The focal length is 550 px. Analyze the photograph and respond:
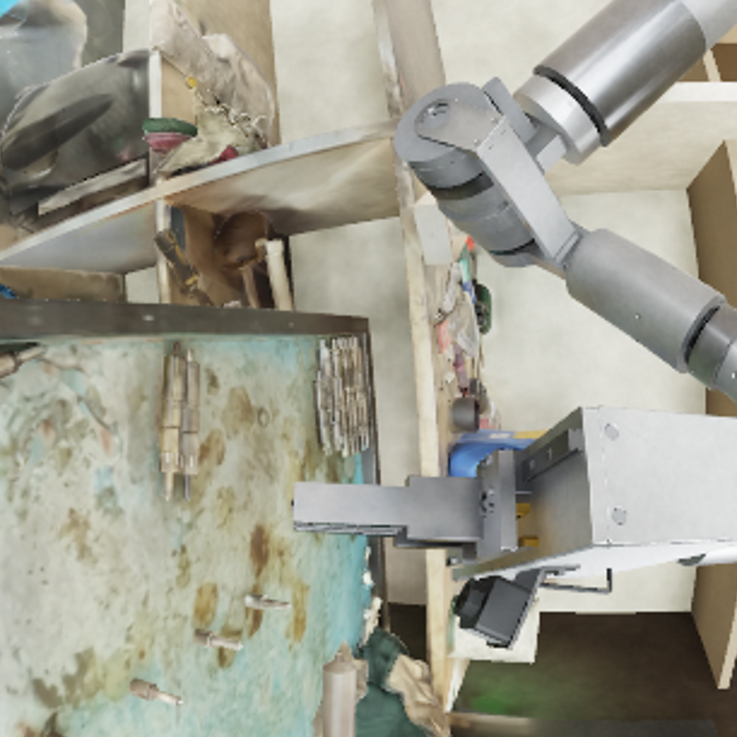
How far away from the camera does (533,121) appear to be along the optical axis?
1.244 ft

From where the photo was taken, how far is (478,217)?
1.242 ft

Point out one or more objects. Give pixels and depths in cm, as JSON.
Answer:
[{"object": "crumpled beige cloth", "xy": [198, 54], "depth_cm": 87.6}]

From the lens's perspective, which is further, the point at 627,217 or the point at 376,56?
the point at 376,56

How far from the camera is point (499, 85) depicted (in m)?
0.337

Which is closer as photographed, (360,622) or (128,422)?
(128,422)

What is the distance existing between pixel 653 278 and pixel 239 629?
0.441 meters

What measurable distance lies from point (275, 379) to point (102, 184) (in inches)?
22.97

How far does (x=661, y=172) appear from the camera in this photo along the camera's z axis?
85.4cm

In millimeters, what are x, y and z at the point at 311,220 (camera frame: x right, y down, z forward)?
(-115, -313, 1126)

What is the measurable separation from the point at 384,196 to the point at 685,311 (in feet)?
2.515

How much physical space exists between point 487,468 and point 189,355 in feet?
0.907

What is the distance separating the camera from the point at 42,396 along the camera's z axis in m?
0.283

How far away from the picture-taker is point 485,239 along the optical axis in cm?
40.6

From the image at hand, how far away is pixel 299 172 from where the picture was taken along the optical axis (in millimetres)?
809

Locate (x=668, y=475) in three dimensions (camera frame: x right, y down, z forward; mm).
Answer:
(97, 32, 157)

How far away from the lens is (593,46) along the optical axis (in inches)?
12.92
